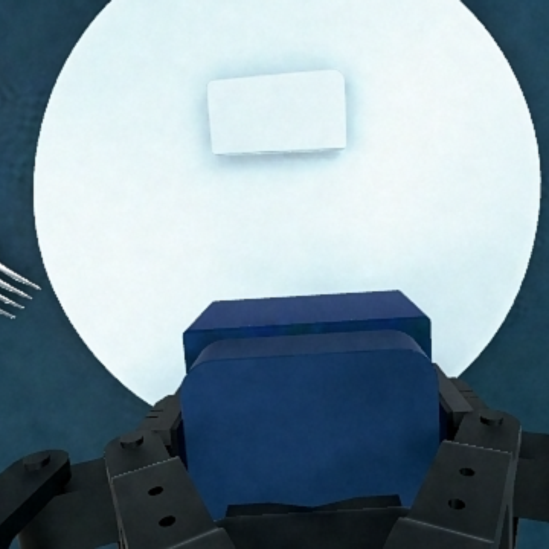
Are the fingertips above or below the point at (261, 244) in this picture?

Below.

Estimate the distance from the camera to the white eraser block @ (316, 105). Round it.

7 in.

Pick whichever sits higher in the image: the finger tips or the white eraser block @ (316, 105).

The white eraser block @ (316, 105).

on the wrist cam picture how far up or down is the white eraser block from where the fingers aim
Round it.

4 in up.

